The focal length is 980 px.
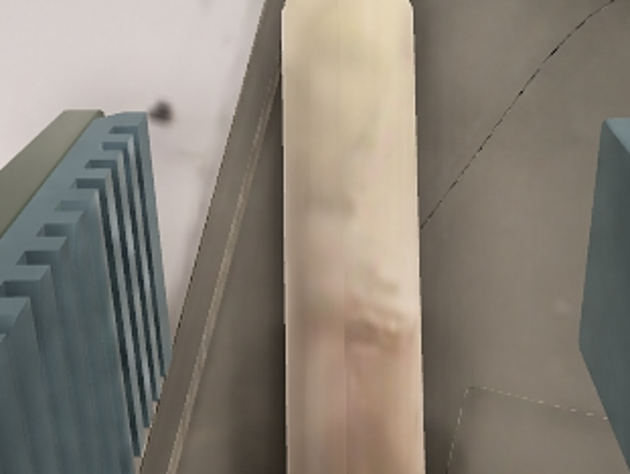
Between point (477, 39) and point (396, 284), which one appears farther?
point (477, 39)

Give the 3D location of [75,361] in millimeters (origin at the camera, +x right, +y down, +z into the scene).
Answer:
(-15, 8, 62)

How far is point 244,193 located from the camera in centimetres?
13.6

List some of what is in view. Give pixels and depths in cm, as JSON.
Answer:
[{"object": "pale syringe", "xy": [331, 422], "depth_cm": 11.7}]

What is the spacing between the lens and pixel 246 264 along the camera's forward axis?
13.9 cm

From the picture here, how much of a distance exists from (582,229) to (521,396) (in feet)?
0.082

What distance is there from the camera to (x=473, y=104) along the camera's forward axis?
0.461ft

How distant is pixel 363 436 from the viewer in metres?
0.116

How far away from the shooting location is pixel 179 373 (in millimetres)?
132

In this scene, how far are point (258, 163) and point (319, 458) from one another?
1.76 inches

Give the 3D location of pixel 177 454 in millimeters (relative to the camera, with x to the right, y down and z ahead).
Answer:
(-19, 30, 132)

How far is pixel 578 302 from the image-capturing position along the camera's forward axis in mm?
136

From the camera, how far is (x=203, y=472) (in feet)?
0.442

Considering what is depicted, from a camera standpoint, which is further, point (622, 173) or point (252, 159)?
point (252, 159)

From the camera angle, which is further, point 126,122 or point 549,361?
point 549,361

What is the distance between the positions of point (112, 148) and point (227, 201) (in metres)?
0.058

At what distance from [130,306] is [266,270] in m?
0.060

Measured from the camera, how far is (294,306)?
0.123 meters
